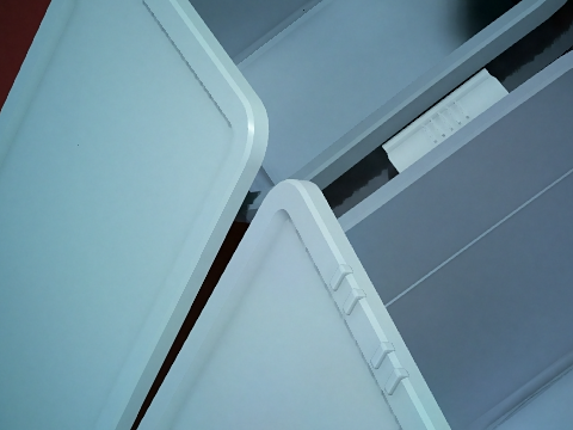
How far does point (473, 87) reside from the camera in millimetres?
2111

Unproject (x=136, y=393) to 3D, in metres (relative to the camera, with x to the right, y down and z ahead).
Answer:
(-0.125, 0.149, 2.194)

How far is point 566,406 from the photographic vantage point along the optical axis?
219.2 centimetres

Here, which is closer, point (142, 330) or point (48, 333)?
point (142, 330)

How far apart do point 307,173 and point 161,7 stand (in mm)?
207

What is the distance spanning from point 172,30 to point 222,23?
409 millimetres

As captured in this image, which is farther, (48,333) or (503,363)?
(48,333)

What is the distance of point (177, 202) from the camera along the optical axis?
2168 mm

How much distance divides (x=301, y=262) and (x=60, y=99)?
444mm

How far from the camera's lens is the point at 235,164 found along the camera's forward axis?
6.834ft

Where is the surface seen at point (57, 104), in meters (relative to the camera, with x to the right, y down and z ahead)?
(-0.205, -0.099, 2.355)

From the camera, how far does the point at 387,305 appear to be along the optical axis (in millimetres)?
2112

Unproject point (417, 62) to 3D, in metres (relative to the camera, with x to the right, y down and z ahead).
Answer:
(0.125, -0.145, 2.505)

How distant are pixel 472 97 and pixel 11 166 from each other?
515mm

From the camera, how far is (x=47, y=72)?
2378 mm

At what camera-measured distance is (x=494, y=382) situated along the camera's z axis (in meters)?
2.198

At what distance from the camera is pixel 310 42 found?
8.498ft

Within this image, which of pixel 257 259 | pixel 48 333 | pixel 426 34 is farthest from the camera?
pixel 426 34

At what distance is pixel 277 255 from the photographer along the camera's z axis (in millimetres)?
2019

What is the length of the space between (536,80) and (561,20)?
0.380ft

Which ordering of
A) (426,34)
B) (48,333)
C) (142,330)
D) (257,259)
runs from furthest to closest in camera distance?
(426,34), (48,333), (142,330), (257,259)

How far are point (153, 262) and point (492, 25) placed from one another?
347 mm

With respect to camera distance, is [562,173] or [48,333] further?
[48,333]
